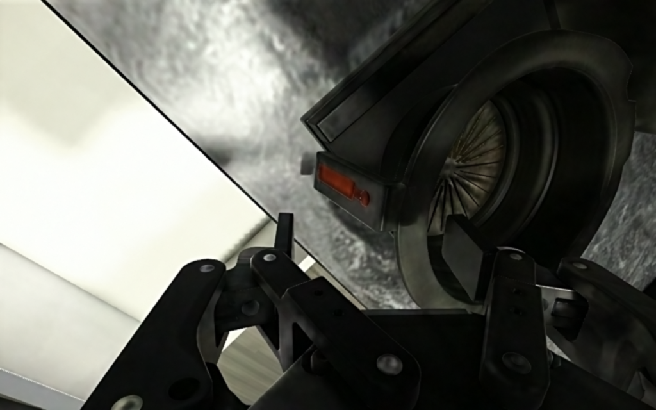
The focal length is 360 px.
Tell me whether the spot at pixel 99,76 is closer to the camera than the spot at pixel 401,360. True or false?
false

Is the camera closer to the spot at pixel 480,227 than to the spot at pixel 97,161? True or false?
true

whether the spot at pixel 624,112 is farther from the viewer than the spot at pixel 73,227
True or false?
false

